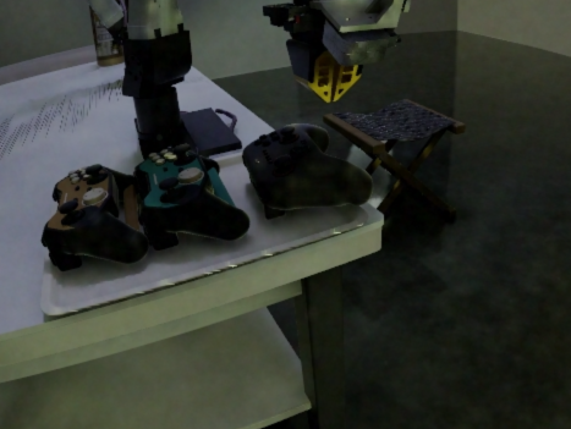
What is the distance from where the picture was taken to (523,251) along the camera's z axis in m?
1.077

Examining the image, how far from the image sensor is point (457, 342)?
2.798ft

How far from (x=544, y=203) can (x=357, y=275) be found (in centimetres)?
69.1

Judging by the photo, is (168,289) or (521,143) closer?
(168,289)

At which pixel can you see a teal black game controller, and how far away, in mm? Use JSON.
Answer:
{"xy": [187, 199], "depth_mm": 368}

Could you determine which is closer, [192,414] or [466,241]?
[192,414]

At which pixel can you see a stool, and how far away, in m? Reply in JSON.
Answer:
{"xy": [385, 127], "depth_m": 1.158}

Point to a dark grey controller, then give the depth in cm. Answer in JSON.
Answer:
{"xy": [286, 160], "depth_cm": 38.9}

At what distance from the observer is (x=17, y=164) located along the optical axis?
24.14 inches

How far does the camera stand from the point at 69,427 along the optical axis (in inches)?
22.19

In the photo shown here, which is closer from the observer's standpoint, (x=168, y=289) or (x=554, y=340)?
(x=168, y=289)

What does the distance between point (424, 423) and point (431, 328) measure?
24.3cm

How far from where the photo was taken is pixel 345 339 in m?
0.905

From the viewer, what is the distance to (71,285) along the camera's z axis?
351mm

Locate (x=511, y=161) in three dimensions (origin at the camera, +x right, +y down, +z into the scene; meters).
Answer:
(0.848, -0.188, 1.533)

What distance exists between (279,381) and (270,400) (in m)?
0.035

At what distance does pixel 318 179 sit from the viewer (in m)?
0.380

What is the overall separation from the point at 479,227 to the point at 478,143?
64.8cm

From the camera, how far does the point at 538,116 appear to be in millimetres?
1934

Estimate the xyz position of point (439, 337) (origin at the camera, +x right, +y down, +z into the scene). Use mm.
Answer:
(314, 261, 873)
